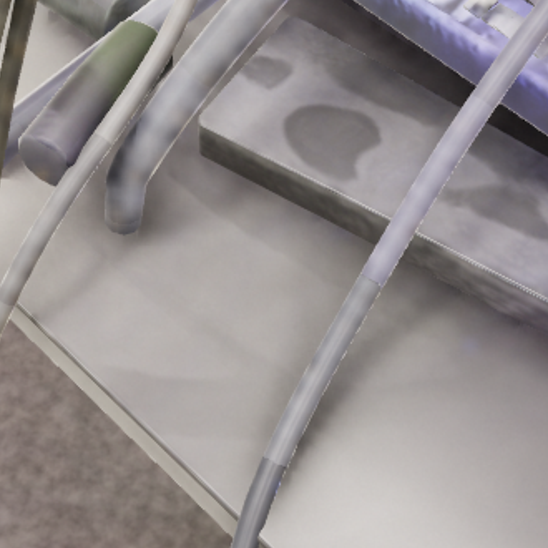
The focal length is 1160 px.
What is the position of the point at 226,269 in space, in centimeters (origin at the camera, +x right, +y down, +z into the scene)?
(-1.2, -0.1, 30.2)

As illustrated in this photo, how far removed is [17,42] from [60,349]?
4.30 inches

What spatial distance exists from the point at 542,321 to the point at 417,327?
1.19 inches

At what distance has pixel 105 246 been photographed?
1.003 feet

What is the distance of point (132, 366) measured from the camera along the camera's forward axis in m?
0.286

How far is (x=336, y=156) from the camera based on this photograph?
1.000 feet

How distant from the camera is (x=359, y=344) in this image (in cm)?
29.1

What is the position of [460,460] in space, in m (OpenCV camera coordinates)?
(0.044, 0.044, 0.274)

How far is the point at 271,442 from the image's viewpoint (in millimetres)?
268

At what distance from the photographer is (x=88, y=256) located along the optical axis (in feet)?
0.997

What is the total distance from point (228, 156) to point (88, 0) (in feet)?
0.205

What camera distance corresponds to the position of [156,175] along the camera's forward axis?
319mm

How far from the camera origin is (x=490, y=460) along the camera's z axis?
10.80 inches

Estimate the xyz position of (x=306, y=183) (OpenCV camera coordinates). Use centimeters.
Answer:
(0.8, -2.4, 30.3)

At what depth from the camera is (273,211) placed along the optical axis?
0.313 metres
